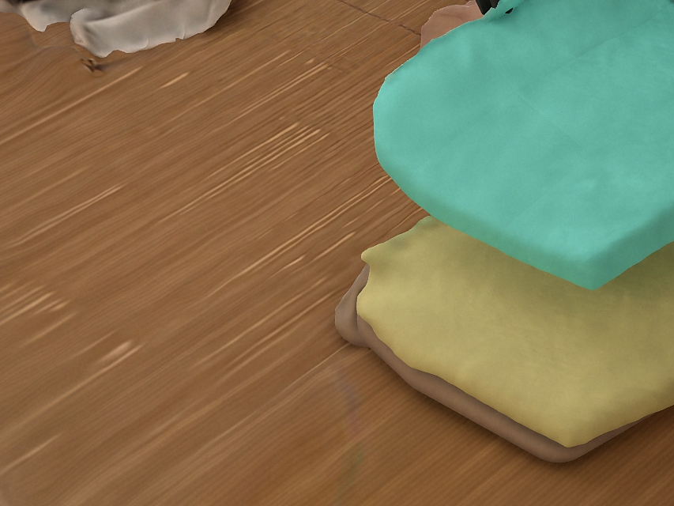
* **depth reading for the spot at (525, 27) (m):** 1.27
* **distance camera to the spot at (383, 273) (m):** 1.24
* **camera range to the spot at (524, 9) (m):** 1.28
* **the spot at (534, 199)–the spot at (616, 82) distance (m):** 0.12
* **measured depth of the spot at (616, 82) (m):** 1.24
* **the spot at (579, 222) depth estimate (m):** 1.17
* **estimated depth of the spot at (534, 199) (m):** 1.19
